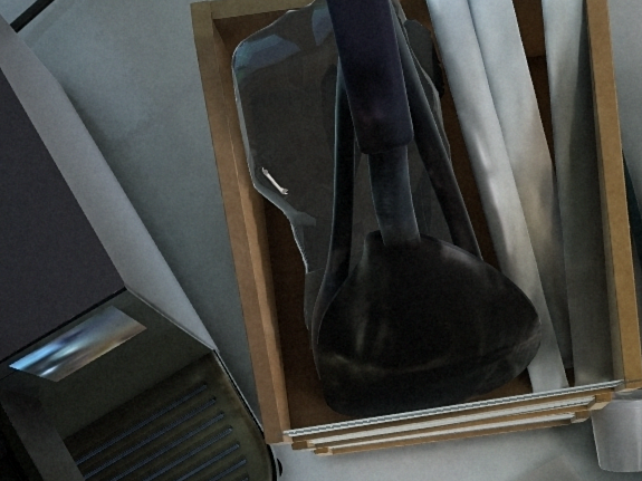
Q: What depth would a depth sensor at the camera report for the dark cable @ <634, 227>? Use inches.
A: ~40 in
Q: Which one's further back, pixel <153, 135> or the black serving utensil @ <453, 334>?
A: pixel <153, 135>
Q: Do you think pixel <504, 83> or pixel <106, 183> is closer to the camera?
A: pixel <504, 83>
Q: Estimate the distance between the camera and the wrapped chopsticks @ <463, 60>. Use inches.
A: ~26 in
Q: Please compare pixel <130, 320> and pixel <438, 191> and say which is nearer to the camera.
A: pixel <438, 191>
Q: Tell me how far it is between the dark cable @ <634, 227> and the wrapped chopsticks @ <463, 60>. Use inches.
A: ~15 in
